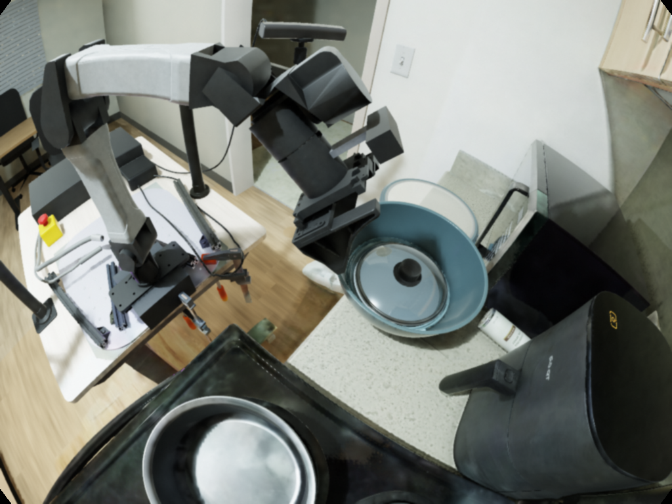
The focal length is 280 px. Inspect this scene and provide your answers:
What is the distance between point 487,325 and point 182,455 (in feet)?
1.906

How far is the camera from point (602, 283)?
0.344 meters

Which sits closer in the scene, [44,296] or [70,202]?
[44,296]

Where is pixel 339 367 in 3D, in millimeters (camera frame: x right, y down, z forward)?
(6, 200, 461)

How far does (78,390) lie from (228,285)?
1.127 metres

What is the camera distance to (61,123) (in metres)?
0.200

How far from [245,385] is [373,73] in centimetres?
100.9

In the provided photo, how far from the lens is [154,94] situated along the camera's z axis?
21.4cm

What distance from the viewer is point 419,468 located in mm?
310

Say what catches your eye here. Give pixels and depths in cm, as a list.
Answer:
- air fryer (480,453): 29.8 cm
- black stepped box (141,171): 76.0 cm
- stop button (50,235): 56.0 cm
- glass lid (408,273): 49.7 cm
- blue bowl (460,253): 55.2 cm
- blue round container (364,247): 57.9 cm

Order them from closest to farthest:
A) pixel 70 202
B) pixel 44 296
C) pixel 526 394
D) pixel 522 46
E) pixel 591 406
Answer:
pixel 591 406 → pixel 526 394 → pixel 44 296 → pixel 522 46 → pixel 70 202

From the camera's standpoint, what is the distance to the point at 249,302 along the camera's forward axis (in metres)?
0.826

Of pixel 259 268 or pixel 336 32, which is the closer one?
pixel 336 32

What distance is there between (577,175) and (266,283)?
1487mm

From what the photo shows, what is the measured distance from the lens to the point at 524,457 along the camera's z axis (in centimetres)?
22.1

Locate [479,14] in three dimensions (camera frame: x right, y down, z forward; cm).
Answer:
(42.0, -69.4, 54.6)

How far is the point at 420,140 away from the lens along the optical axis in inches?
37.17

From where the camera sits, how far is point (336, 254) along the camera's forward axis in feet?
1.083
